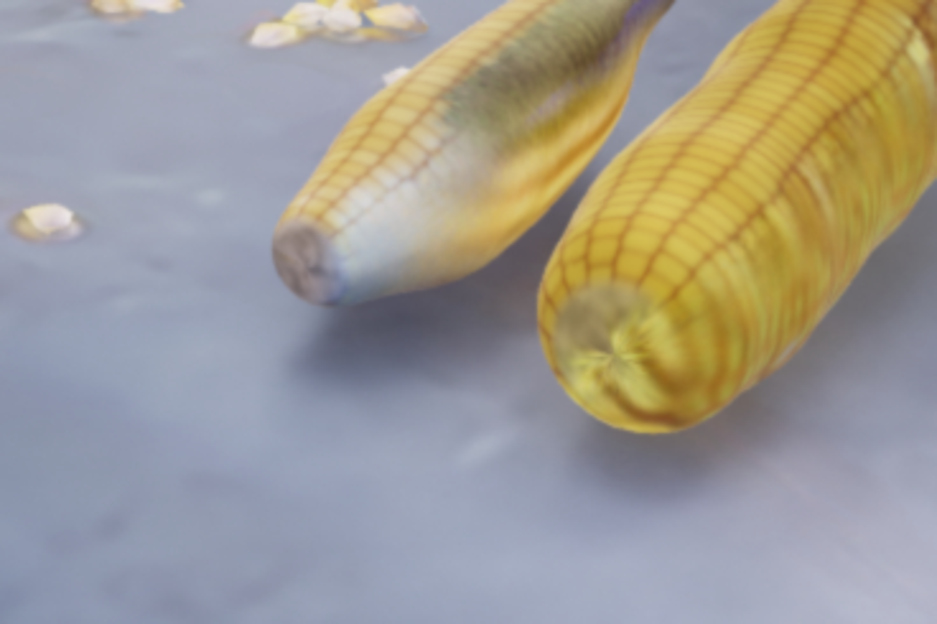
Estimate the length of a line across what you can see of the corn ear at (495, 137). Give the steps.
Real size ≈ 4.0 cm
Endpoints: (420, 62), (557, 199)
Size in the image = √((557 - 420)² + (199 - 62)²) = 194 px
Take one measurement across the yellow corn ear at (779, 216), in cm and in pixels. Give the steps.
Real size ≈ 4.8 cm
Endpoints: (669, 107), (847, 284)
Size in the image = √((847 - 669)² + (284 - 107)²) = 251 px
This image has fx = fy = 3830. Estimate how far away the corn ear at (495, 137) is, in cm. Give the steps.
Depth = focal length · real size / size in the image = 3830 · 4.0 / 194 = 79.0 cm
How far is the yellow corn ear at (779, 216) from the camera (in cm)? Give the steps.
Depth = focal length · real size / size in the image = 3830 · 4.8 / 251 = 73.2 cm
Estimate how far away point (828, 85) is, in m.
0.749
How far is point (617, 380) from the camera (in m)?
0.689
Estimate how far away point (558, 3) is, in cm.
79.9
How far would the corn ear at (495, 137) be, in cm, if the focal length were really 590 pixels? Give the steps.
Depth = focal length · real size / size in the image = 590 · 4.0 / 194 = 12.2 cm
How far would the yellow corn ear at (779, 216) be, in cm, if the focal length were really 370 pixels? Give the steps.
Depth = focal length · real size / size in the image = 370 · 4.8 / 251 = 7.1 cm
